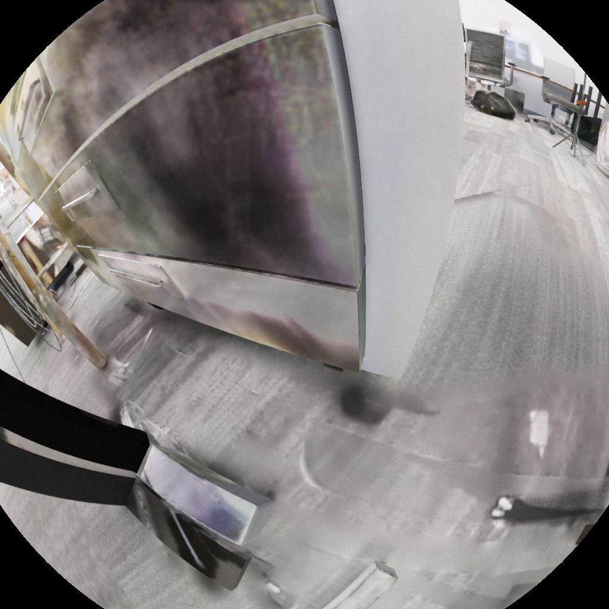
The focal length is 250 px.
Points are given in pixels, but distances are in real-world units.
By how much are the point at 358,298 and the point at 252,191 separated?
3.53 inches

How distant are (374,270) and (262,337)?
0.17 meters

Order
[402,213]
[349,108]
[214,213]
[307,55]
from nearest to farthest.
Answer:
[307,55] < [349,108] < [402,213] < [214,213]

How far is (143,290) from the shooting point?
345 millimetres

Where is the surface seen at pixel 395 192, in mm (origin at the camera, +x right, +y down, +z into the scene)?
(40, -49, 99)

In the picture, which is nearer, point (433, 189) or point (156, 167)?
point (433, 189)

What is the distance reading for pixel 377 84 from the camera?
0.06 metres

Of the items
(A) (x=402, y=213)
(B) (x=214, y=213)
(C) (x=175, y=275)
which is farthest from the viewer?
(C) (x=175, y=275)

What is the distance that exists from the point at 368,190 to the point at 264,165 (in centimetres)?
4.8

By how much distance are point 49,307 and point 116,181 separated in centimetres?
56.3

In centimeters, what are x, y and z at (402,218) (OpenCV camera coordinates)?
(4.7, -4.1, 10.8)

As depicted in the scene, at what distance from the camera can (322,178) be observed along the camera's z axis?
9.5 centimetres

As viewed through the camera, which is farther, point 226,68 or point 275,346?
point 275,346

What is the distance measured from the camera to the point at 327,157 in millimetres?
86

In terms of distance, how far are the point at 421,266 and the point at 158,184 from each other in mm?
171

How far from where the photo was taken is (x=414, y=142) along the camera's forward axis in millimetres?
77

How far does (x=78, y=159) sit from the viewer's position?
0.439 feet

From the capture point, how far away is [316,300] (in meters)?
0.17

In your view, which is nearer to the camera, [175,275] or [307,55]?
[307,55]

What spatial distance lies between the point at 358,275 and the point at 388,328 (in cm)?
6.6

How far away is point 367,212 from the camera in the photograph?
114 millimetres

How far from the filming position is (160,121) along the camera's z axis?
0.09 m

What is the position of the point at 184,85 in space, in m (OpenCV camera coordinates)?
(-0.053, -0.097, 0.072)
